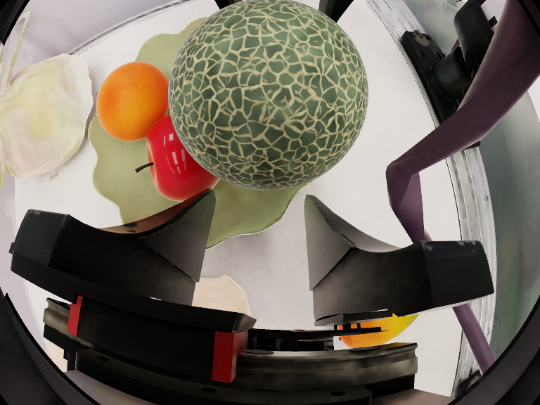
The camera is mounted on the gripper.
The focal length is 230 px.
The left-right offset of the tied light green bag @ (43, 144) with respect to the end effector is twenty-six centimetres left.
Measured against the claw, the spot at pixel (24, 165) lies left.
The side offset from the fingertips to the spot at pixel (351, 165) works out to nine centimetres right.
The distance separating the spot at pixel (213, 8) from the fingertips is thirty-one centimetres.
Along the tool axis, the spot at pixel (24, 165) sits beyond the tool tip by three centimetres.
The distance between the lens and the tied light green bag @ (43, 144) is sixteen centimetres.
